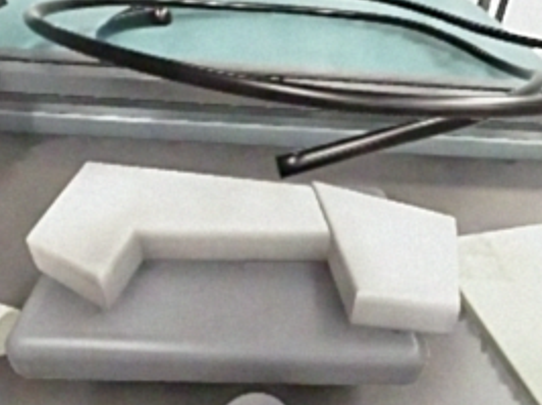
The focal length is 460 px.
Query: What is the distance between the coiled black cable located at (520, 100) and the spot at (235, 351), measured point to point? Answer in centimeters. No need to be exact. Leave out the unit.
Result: 8
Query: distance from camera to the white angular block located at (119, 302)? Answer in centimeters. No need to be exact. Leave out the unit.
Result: 7
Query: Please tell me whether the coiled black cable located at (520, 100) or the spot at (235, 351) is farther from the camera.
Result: coiled black cable located at (520, 100)
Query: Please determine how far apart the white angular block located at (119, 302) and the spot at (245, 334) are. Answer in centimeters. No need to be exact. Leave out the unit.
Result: 2
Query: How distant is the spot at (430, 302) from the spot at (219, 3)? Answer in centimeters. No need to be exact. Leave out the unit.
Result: 25
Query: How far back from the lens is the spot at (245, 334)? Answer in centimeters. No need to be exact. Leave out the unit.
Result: 6
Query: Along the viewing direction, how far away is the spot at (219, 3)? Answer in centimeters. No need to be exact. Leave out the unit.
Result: 28
